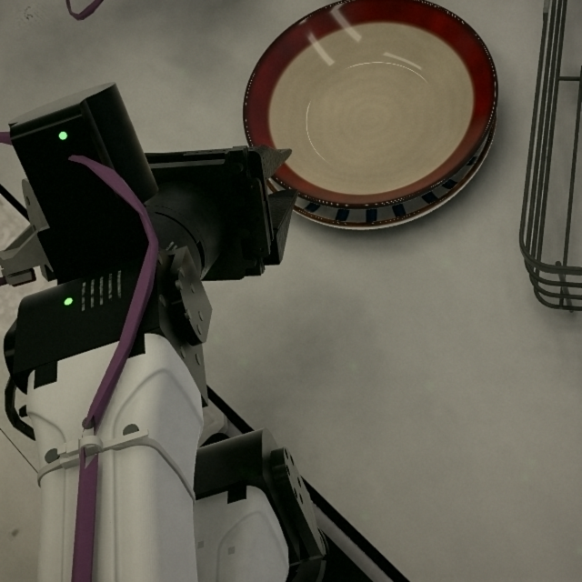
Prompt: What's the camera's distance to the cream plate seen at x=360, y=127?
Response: It's 78 cm away.

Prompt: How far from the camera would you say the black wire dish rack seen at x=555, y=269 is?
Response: Depth: 58 cm.

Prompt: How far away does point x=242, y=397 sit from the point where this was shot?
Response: Estimated at 72 cm.

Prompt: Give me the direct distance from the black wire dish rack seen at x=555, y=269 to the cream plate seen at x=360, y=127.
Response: Roughly 25 cm in a straight line.

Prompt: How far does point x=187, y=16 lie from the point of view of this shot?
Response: Its depth is about 89 cm.

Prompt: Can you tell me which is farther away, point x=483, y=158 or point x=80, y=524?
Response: The farther one is point x=483, y=158.

